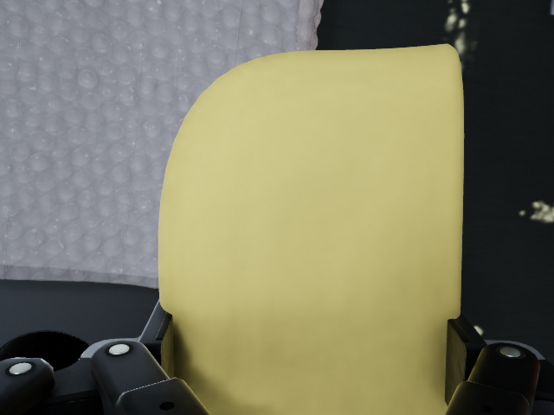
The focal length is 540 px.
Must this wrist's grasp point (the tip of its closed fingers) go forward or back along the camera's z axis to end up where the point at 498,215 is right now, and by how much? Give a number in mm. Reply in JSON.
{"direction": "forward", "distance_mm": 158}

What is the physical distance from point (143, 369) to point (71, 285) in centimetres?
21.8

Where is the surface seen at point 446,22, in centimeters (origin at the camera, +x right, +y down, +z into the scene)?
(9.5, -10.4, 30.3)

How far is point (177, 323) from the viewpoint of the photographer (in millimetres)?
139

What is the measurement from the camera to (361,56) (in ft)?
0.43

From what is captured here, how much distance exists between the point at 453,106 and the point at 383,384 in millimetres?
72

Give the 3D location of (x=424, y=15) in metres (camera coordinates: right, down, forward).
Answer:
(0.082, -0.107, 0.301)

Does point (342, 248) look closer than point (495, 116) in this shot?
Yes

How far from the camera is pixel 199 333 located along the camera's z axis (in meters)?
0.14

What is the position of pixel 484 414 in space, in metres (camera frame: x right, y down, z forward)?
(0.034, 0.034, 0.088)

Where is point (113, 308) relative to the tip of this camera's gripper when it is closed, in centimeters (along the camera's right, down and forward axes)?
(-10.2, 2.5, 14.2)

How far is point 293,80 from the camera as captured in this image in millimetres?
128

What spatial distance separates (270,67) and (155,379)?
75 mm

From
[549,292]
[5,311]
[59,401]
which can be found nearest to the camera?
[59,401]

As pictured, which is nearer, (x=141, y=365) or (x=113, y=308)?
(x=141, y=365)

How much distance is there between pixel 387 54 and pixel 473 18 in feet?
0.66

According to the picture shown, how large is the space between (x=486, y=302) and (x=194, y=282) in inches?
10.08

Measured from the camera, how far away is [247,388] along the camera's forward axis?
0.443 ft

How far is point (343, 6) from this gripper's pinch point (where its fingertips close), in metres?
0.19

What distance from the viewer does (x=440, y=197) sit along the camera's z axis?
0.439 feet

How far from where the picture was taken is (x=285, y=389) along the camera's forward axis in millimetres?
135

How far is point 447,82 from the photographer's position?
0.13m

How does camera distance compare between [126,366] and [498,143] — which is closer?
[126,366]

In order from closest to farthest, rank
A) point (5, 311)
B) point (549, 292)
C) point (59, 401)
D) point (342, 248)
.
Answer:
point (59, 401) < point (342, 248) < point (5, 311) < point (549, 292)

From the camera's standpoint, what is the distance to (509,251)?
1.091 ft

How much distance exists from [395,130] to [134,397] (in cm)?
8.2

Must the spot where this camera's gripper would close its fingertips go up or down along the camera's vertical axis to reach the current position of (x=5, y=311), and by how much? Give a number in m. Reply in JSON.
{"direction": "down", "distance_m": 0.026}
